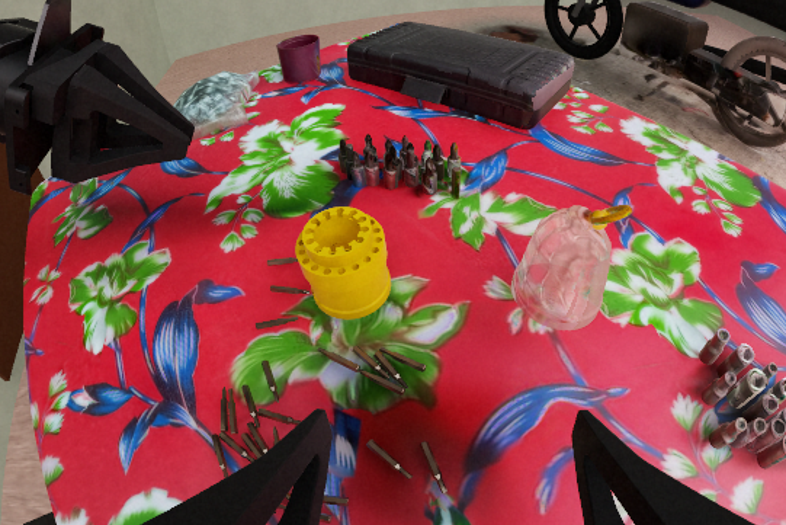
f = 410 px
Left/right offset of the yellow tiered screwdriver bit holder located at 347,272 with respect to the end effector? Round it.
0.05 metres left.
distance camera the black plastic tool case located at 538,83
Round it.
0.37 metres.
TCP to the translucent dome located at 574,237, side/vertical/depth components? Round it.
0.06 metres right / 0.02 metres up / 0.10 metres forward.
lateral/vertical alignment correction for the point at 32,150
Round it.
0.23 metres left / 0.09 metres up.
I'm teleoperating. How do I nudge the gripper in its own frame to get to the point at 734,435? Round it.
0.14 metres right / 0.05 metres down / 0.02 metres forward.
How much do the fingers need to go left or right to get in line with the black plastic tool case located at 538,83? Round it.
0.08 metres right.
What is the depth value of the yellow tiered screwdriver bit holder located at 347,272? Round it.
0.20 metres.
fingertips to the point at 340,301 under 0.06 metres?
No.
